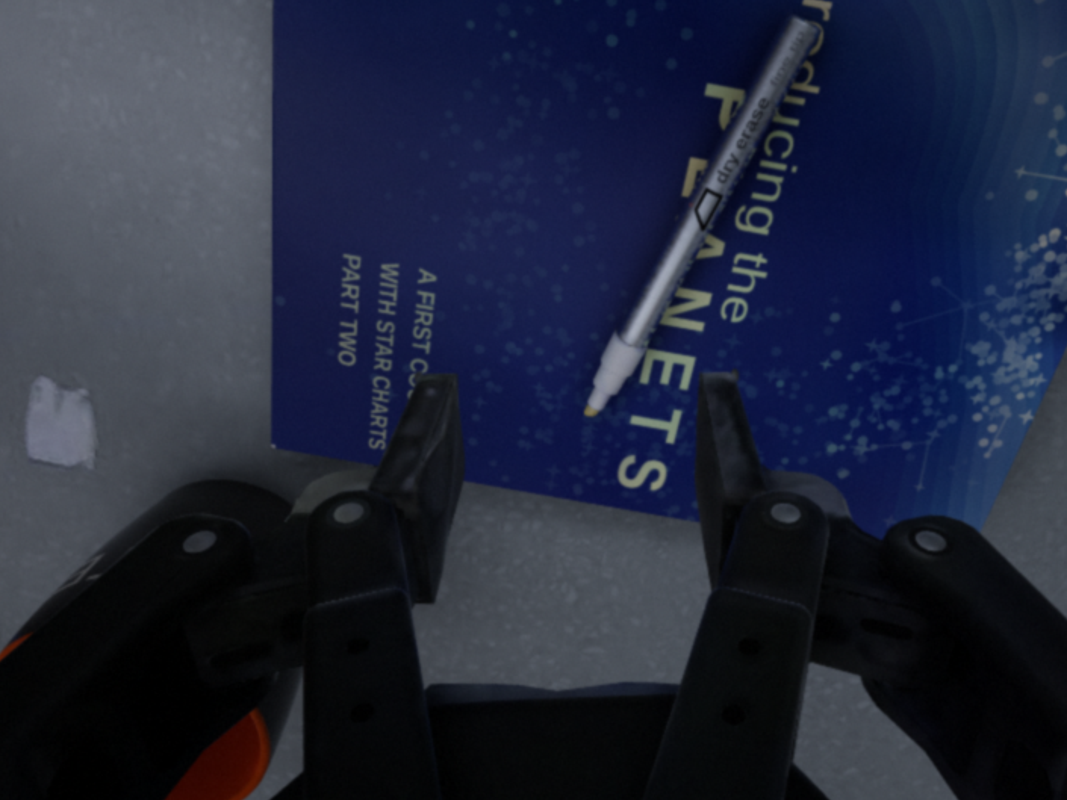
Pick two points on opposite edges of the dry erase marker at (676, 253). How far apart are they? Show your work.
Actual size ≈ 12.5 cm
Edges: (587, 415), (805, 19)
Size in pixels = sqrt((805 - 587)^2 + (415 - 19)^2) = 452 px
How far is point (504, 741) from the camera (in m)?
0.091
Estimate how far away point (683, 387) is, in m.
0.268
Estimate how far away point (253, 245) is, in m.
0.290
